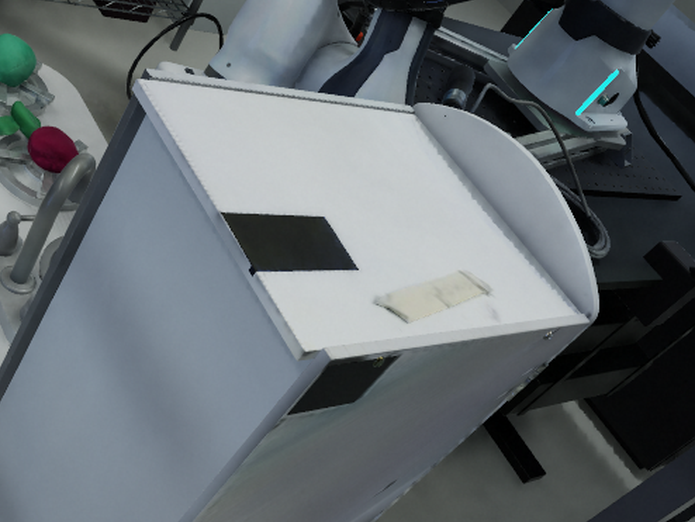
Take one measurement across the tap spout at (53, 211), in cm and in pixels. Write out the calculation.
True span: about 15.7 cm
Edge pixels: (10, 277), (91, 155)
Apparent span = sqrt((91 - 10)^2 + (277 - 155)^2) = 146 px
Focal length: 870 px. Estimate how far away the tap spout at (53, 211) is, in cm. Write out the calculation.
Depth = focal length * true span / apparent span = 870 * 15.7 / 146 = 93.6 cm
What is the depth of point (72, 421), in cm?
73.7
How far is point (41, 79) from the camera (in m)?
1.211
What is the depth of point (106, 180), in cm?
66.4
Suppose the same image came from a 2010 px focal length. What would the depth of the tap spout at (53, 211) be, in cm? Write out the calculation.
Depth = focal length * true span / apparent span = 2010 * 15.7 / 146 = 216.1 cm
